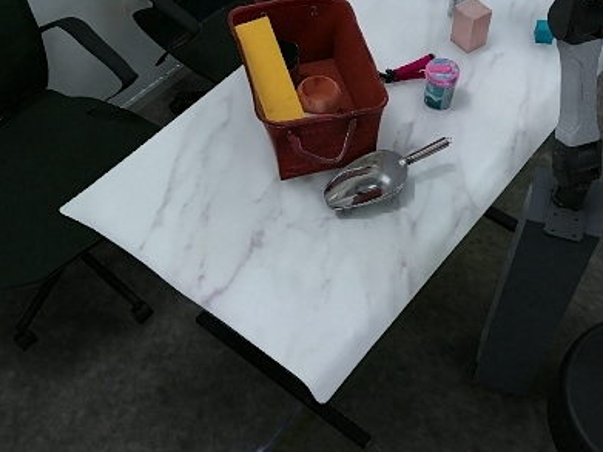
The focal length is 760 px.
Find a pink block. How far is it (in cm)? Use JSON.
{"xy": [472, 37], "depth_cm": 173.8}
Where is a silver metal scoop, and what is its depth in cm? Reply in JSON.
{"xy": [383, 172], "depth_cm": 151.3}
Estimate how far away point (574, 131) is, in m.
1.362
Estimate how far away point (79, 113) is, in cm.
202.2
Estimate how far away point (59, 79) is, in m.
2.278
